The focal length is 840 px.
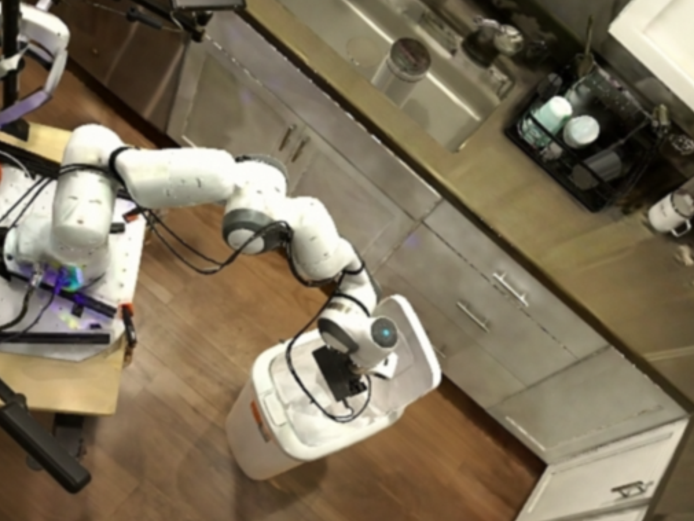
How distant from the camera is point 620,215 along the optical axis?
2.34 metres

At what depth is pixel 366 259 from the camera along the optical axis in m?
2.67

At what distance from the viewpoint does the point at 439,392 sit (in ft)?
9.79

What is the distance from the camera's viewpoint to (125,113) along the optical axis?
3.02 meters

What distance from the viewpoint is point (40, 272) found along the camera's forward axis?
6.076 feet

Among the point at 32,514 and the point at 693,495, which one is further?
the point at 32,514

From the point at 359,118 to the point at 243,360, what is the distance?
98.8cm

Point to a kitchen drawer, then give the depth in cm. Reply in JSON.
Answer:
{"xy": [480, 296], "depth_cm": 242.9}

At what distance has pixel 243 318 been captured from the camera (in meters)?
2.86

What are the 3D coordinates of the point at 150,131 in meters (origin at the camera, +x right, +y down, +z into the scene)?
(-0.691, -0.455, 3.026)

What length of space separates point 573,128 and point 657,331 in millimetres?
591

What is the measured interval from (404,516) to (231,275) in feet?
3.25

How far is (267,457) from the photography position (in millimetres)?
2349

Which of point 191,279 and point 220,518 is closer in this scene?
point 220,518

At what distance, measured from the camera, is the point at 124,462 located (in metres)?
2.57

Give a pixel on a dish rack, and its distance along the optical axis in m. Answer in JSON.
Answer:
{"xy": [590, 172], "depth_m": 2.218}

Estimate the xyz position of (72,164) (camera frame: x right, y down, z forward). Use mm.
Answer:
(-512, -179, 1611)

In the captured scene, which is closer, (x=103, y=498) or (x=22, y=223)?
(x=22, y=223)

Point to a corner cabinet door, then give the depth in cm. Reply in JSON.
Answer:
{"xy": [606, 490], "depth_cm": 234.9}

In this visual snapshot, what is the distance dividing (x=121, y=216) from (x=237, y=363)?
87.0cm
